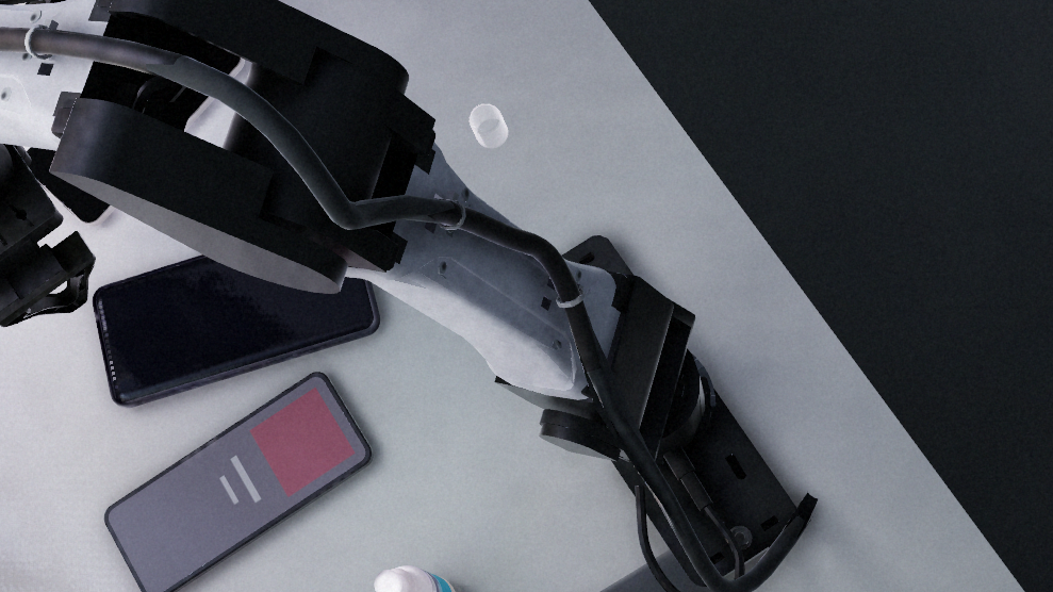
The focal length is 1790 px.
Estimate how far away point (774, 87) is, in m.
1.937
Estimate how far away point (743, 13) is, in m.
1.969
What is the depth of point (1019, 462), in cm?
177.2
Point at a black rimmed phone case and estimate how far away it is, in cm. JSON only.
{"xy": [134, 404], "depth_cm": 106.4}
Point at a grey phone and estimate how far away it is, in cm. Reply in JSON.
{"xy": [290, 428], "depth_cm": 104.1}
